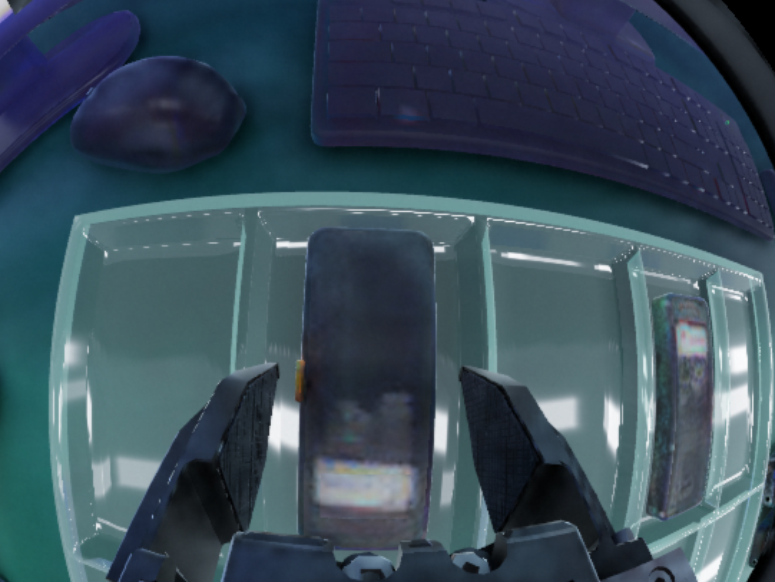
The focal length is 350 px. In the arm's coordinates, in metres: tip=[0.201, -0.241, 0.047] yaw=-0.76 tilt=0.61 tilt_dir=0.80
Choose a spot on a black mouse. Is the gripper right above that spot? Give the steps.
Black mouse: pixel (184, 105)
Going straight down, the gripper lands at: (374, 360)
Gap right in the picture ≈ -0.084 m
Gap up in the picture ≈ 0.105 m
Picture right, in the arm's axes = (cos(yaw), sin(yaw)) = (cos(-0.76), sin(-0.76)) = (0.725, -0.689)
Picture up, in the arm's axes = (-sin(yaw), cos(yaw)) = (0.689, 0.725)
Move = gap right × picture right + gap up × picture up = -0.084 × (0.725, -0.689) + 0.105 × (0.689, 0.725) = (0.011, 0.134) m
New position = tip + move = (0.201, -0.241) + (0.011, 0.134) = (0.212, -0.107) m
Length of the move = √(0.011² + 0.134²) = 0.134 m
Lined up (within 0.02 m)? 0.134 ≥ 0.02, so no
